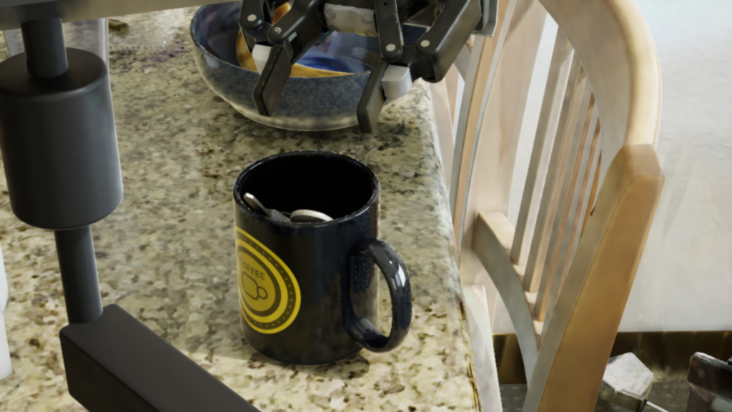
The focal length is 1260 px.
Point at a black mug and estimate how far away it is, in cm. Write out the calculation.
Location: (289, 295)
Edge pixels: (316, 150), (329, 363)
Size in pixels = sqrt((329 - 316)^2 + (363 - 150)^2) = 213 px
Real size ≈ 12.5 cm
Distance = focal length * real size / size in pixels = 1260 * 12.5 / 213 = 73.9 cm
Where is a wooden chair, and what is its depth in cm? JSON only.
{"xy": [557, 294], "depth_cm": 108.0}
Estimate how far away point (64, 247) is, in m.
0.28
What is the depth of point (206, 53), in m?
0.93
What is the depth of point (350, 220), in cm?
68.2
